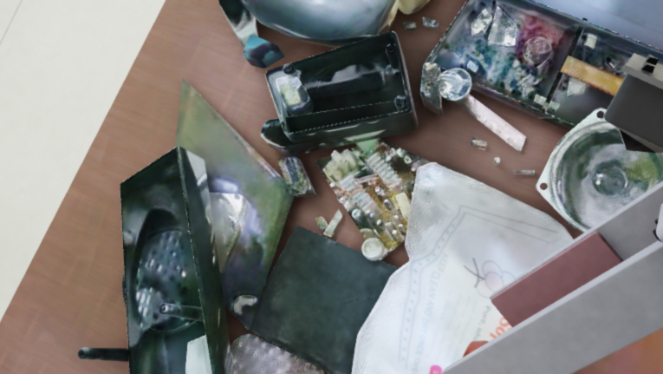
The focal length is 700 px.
1. camera to the yellow-gold strip at pixel (600, 81) distance pls
around 20.3 in
2. Tell me the distance from the viewpoint to the circuit board at pixel (363, 181).
around 21.7 in
3. Quick one: depth of the black plastic housing at pixel (175, 334)?
around 21.5 in
4. Tell me the distance from the viewpoint to pixel (621, 248).
around 10.5 in
